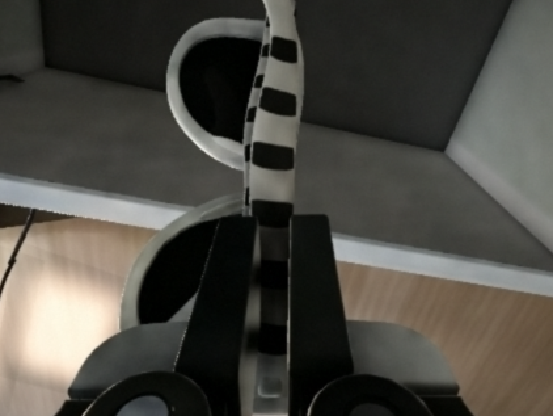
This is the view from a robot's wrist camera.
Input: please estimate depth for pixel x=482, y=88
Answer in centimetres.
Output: 41.7cm
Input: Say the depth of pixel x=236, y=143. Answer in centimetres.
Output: 11.4cm
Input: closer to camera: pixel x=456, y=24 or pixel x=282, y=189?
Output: Pixel x=282, y=189
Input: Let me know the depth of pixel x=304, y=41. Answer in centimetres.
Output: 41.2cm
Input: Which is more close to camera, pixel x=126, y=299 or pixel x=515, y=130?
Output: Pixel x=126, y=299
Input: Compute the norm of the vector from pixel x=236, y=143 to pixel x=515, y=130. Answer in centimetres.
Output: 33.7cm
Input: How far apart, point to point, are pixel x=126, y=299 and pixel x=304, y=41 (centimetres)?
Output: 38.4cm
